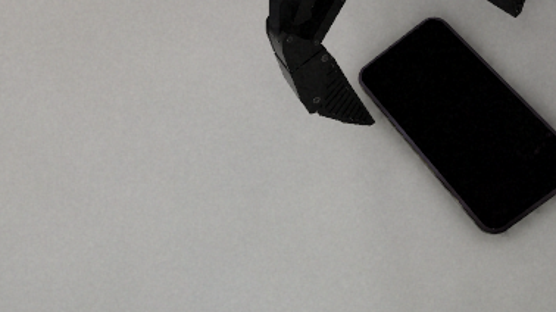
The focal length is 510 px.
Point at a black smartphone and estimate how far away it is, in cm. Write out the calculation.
Position in the image: (481, 161)
Opposite edges: (399, 38), (540, 205)
Span in pixels = √((540 − 399)² + (205 − 38)²) = 219 px
Real span ≈ 15.2 cm
Depth = focal length × real span ÷ span in pixels = 510 × 15.2 ÷ 219 = 35.4 cm
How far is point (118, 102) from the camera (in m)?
0.47
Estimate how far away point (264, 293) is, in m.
0.38
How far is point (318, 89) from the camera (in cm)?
29.2
